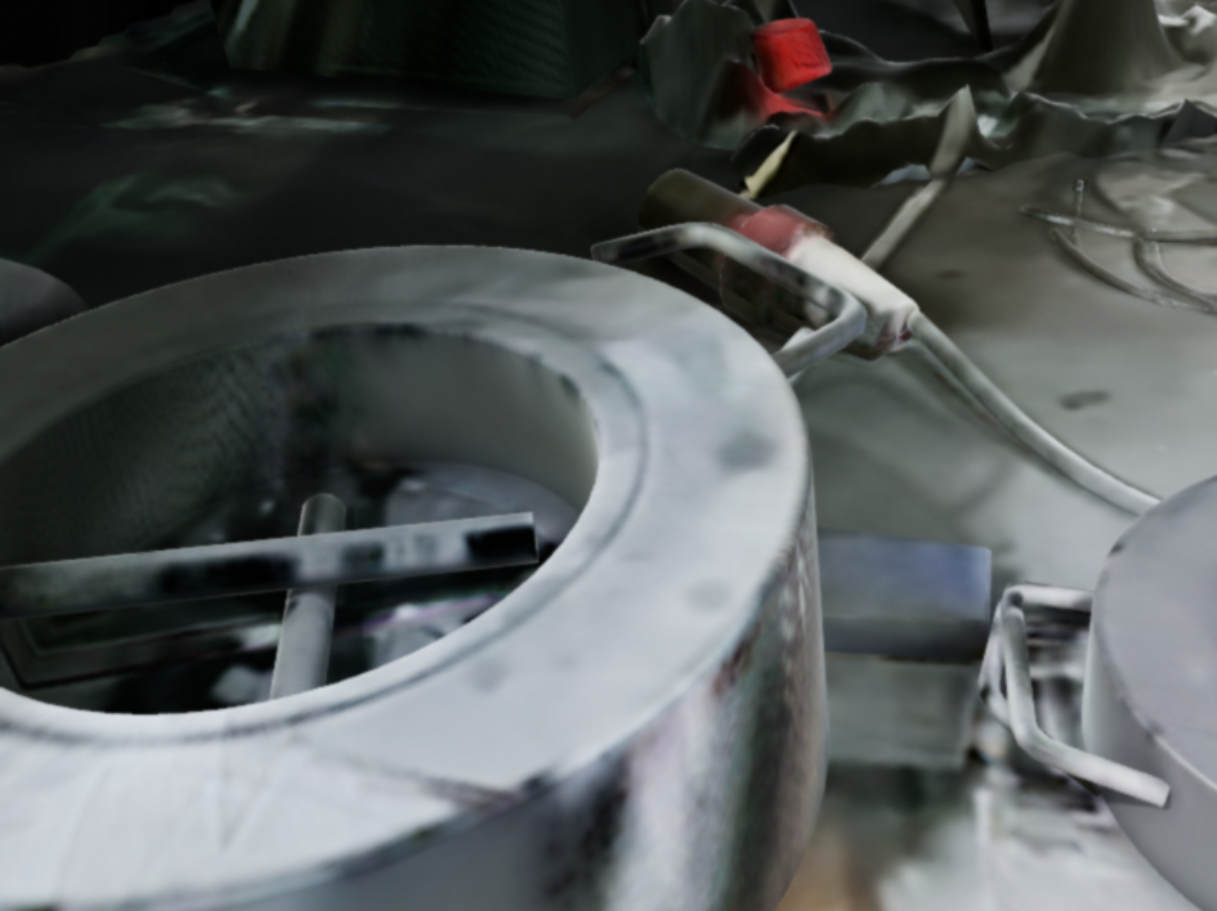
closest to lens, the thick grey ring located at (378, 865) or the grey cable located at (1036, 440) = The thick grey ring
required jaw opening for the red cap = 54mm
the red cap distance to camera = 1101mm
